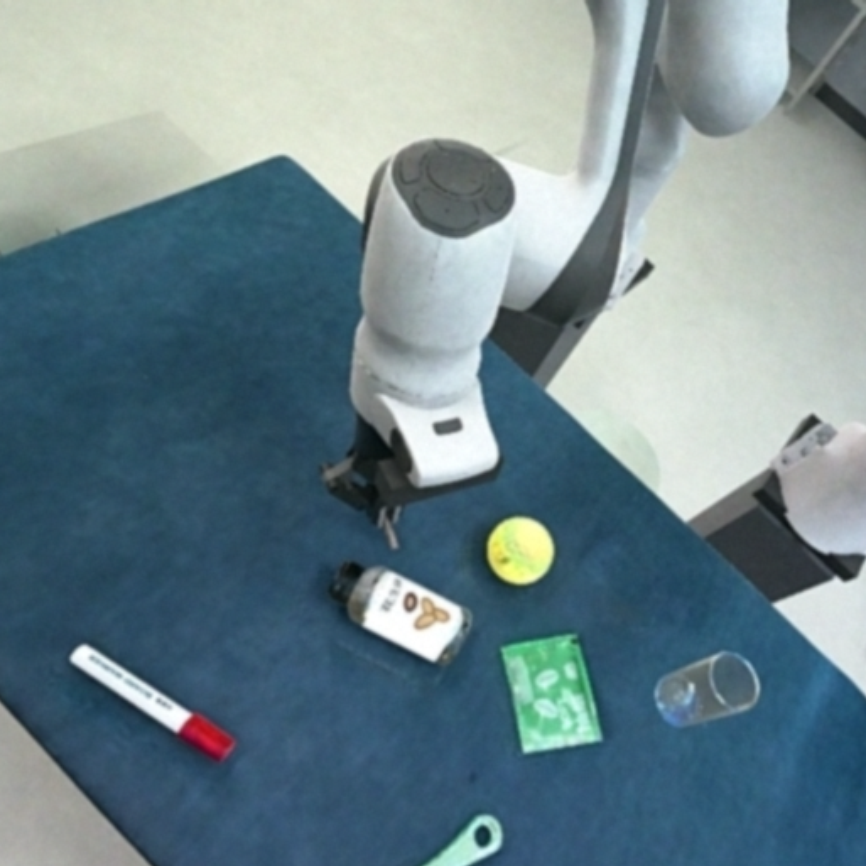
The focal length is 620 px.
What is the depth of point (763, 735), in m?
0.685
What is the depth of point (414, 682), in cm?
57.8
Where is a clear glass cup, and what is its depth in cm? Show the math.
Pixel: (721, 692)
Opposite edges: (656, 707), (756, 674)
Size in pixels = √((756 − 656)² + (707 − 674)²) = 105 px
True size ≈ 10.9 cm
Distance = focal length × true size / size in pixels = 620 × 10.9 / 105 = 64.4 cm
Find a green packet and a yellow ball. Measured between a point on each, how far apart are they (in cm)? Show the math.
Green packet: pixel (537, 664), depth ≈ 62.2 cm
Yellow ball: pixel (517, 561), depth ≈ 60.9 cm
Gap across the image ≈ 10.7 cm
Depth gap = 62.2 − 60.9 = 1.3 cm
Straight-line distance = √(gap across the image² + depth gap²) = √(10.7² + 1.3²) = 10.8 cm
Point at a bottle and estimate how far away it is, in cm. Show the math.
Pixel: (438, 627)
Opposite edges: (355, 587), (463, 641)
Size in pixels = √((463 − 355)² + (641 − 587)²) = 121 px
True size ≈ 10.7 cm
Distance = focal length × true size / size in pixels = 620 × 10.7 / 121 = 54.8 cm
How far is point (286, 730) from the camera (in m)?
0.524
